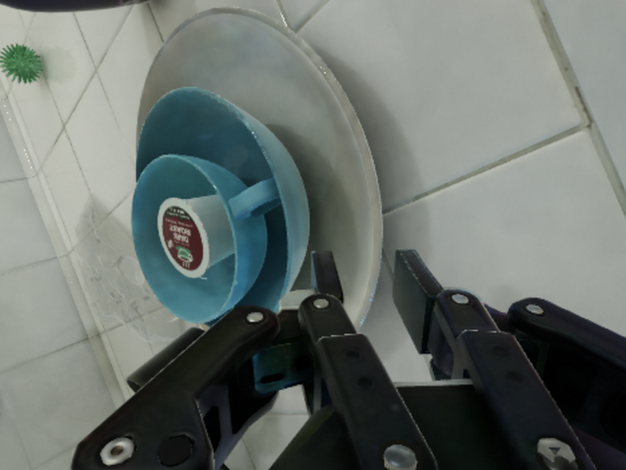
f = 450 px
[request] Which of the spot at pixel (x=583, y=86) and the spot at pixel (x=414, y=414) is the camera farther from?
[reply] The spot at pixel (x=583, y=86)
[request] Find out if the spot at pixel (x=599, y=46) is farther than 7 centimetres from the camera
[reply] Yes
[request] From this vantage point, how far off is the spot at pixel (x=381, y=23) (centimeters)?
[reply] Roughly 21.4 centimetres
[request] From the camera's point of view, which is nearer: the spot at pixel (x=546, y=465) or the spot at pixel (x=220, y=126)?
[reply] The spot at pixel (x=546, y=465)
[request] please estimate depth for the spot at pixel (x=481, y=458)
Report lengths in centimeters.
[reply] Roughly 7.9 centimetres
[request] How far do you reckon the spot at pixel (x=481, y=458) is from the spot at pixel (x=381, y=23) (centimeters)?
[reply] Roughly 19.4 centimetres
